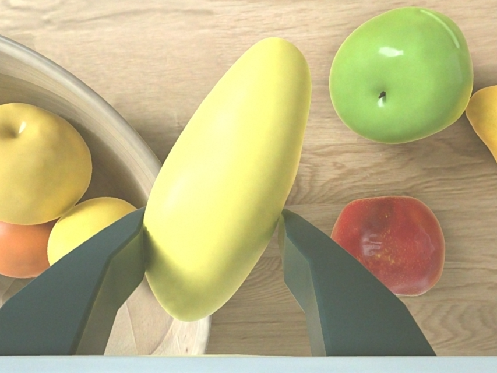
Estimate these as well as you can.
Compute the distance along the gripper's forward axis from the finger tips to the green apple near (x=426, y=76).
5.4 cm.
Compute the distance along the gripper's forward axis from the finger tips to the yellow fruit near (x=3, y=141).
6.2 cm.
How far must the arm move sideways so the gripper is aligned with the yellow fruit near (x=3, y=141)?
12.4 cm to the left.
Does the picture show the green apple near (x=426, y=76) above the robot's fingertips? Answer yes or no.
Yes.
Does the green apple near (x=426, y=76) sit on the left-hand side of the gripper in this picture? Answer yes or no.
No.
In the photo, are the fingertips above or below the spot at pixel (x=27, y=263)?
Above.
